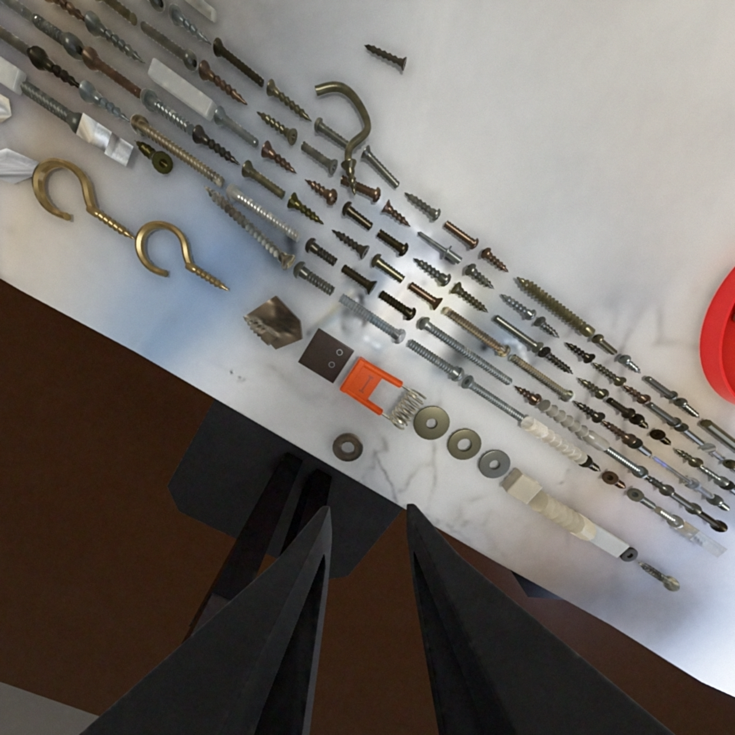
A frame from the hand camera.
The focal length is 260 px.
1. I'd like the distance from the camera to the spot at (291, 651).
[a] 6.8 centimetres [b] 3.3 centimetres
a
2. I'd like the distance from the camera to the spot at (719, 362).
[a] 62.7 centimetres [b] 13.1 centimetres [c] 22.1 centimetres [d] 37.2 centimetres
b
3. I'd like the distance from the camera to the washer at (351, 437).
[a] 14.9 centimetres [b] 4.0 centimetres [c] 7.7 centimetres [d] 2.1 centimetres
a
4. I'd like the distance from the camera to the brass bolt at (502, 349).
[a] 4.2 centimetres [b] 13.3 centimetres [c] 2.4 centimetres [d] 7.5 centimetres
b
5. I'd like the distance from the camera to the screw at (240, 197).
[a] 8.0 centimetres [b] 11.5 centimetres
b
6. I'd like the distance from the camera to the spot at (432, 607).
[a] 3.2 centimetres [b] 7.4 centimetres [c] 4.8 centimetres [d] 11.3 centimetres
b
